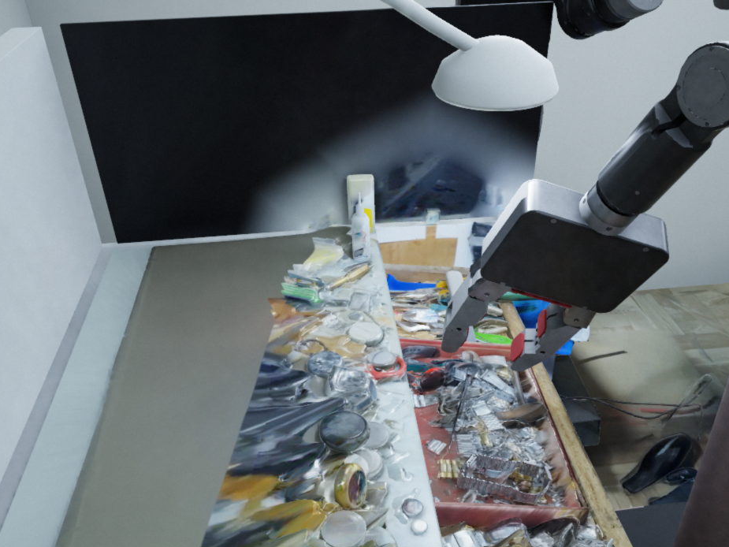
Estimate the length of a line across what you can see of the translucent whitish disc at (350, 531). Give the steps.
True size: about 3.9 cm
Opposite edges: (323, 524), (365, 535)
Size in the image = sqrt((365 - 323)^2 + (535 - 524)^2) = 43 px
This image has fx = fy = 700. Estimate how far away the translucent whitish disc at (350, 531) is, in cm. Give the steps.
Distance = focal length * true size / size in the image = 700 * 3.9 / 43 = 63.5 cm
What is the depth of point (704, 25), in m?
2.10
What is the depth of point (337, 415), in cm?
71.5
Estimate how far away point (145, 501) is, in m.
0.66
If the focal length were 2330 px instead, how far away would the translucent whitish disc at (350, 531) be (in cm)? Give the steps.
Distance = focal length * true size / size in the image = 2330 * 3.9 / 43 = 211.3 cm
